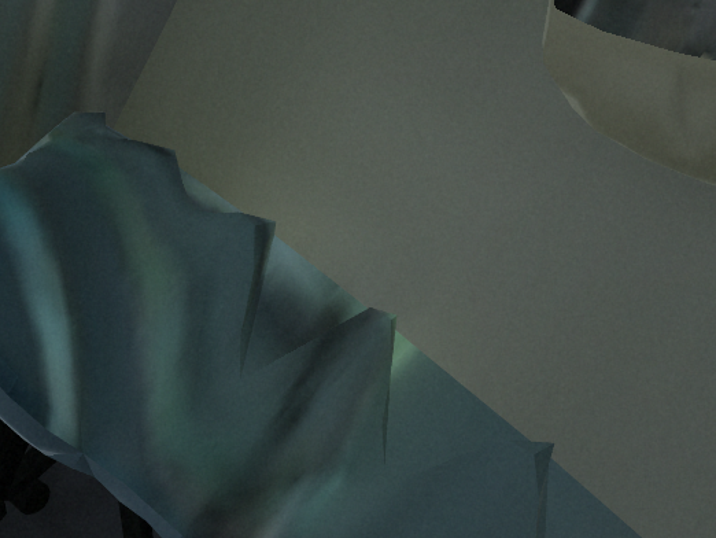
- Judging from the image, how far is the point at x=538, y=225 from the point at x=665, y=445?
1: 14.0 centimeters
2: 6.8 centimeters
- 1: 14.0 centimeters
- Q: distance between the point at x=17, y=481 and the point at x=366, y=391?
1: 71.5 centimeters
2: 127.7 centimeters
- 2: 127.7 centimeters
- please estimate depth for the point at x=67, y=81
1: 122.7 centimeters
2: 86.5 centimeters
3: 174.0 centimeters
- 2: 86.5 centimeters
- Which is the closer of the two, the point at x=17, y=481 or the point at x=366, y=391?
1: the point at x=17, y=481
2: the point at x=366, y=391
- 2: the point at x=366, y=391
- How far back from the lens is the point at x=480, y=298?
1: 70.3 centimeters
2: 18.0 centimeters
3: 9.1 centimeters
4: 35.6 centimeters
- 1: 70.3 centimeters
